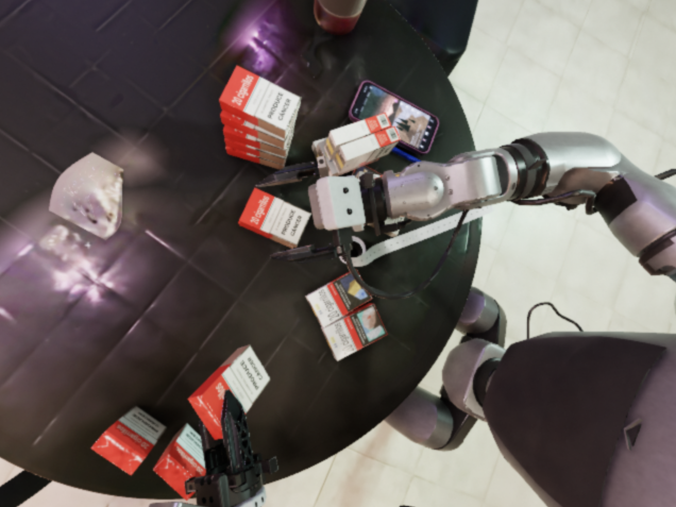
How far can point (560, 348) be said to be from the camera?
15.11 inches

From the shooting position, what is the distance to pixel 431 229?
0.581 m

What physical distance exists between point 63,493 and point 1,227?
1108 millimetres

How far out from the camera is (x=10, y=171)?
0.456 metres

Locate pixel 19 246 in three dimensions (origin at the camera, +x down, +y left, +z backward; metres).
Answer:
(-0.010, 0.440, -0.449)

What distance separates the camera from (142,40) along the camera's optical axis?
513mm

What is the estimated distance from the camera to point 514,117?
1546 millimetres

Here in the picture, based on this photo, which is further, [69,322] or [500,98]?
[500,98]

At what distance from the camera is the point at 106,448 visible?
367 mm

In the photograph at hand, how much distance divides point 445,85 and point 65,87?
24.88 inches

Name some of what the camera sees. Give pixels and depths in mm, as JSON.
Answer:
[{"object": "translucent wrapper scrap", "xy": [84, 199], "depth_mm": 465}, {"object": "flat cigarette pack", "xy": [326, 306], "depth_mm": 505}]

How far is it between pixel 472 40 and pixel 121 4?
1563 millimetres

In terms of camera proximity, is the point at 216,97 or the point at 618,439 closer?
the point at 618,439

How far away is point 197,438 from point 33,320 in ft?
0.904

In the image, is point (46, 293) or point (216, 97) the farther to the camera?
point (216, 97)

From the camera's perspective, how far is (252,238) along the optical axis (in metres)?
0.516

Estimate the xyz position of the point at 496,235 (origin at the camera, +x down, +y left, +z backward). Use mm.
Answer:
(-81, -711, -1454)

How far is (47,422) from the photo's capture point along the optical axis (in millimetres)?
434
